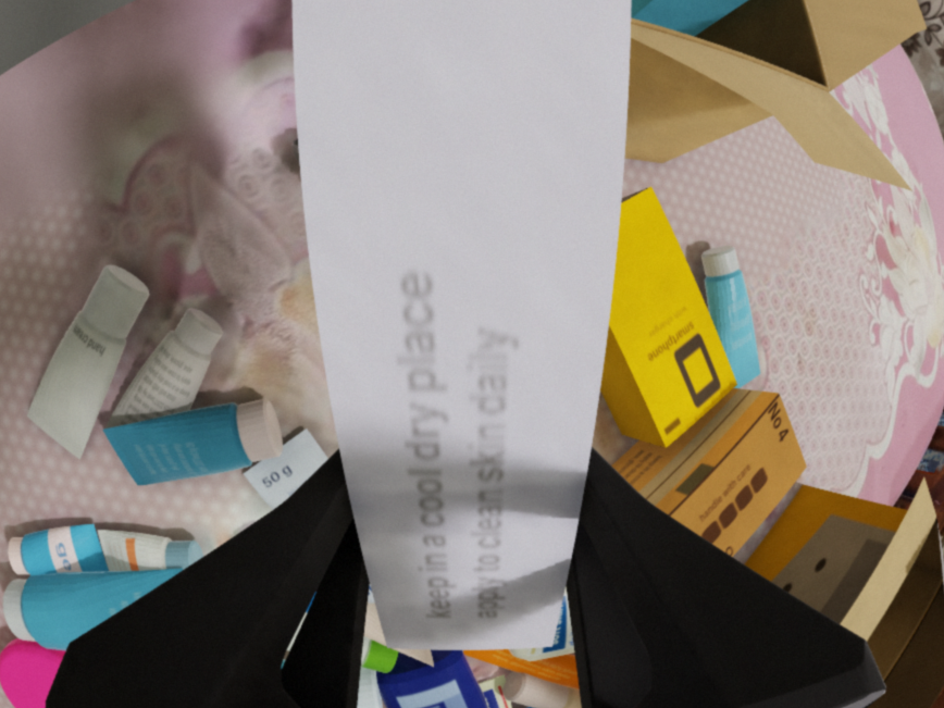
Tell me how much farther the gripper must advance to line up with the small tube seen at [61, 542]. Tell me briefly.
Looks like 7.1 cm.
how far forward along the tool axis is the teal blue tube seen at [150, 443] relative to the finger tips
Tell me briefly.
12.4 cm from the fingertips.
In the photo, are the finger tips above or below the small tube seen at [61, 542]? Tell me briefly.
The finger tips appear above the small tube seen at [61, 542] in the photo.
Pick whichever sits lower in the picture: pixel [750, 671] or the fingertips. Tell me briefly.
In the picture, pixel [750, 671] appears lower than the fingertips.
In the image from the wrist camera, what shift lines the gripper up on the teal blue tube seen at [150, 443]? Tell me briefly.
About 20.1 cm to the left and 13.0 cm down.
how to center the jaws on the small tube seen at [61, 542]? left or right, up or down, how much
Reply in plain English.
28.7 cm to the left and 19.0 cm down to line up with the small tube seen at [61, 542].
